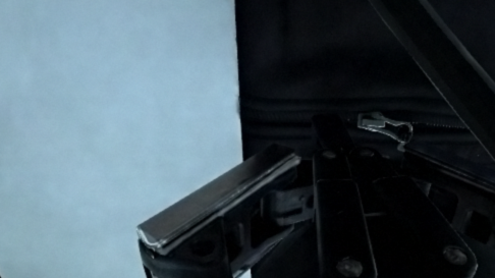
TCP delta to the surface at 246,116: 36 millimeters left; 1 millimeter up; 18 millimeters forward
